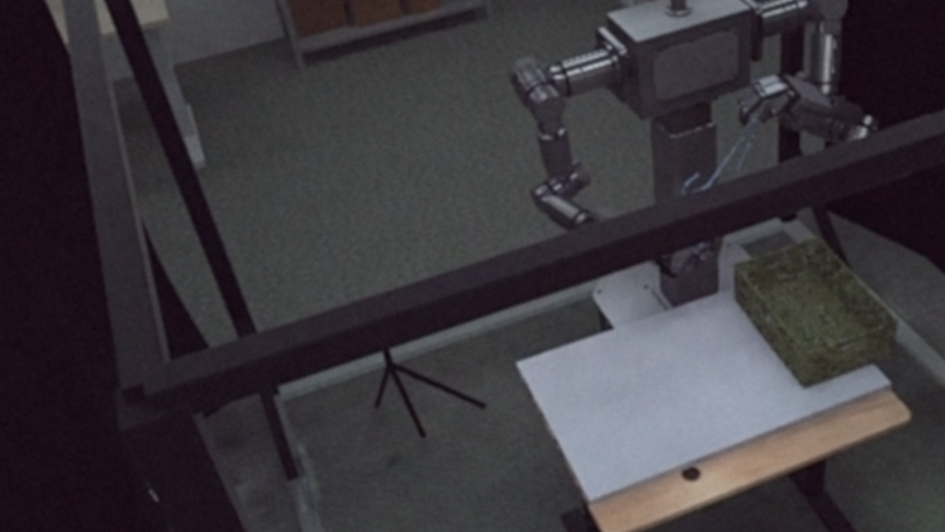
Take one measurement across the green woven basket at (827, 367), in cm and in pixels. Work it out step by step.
True size ≈ 28.8 cm
Edge pixels: (769, 345), (855, 276)
Size in pixels = √((855 - 769)² + (345 - 276)²) = 110 px
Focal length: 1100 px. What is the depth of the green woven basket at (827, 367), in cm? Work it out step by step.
Distance = focal length × true size / size in pixels = 1100 × 28.8 / 110 = 288.0 cm
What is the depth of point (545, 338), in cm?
384.8
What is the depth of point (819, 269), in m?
3.01
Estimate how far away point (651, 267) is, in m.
3.46
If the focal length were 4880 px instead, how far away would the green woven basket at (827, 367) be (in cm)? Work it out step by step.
Distance = focal length × true size / size in pixels = 4880 × 28.8 / 110 = 1277.7 cm
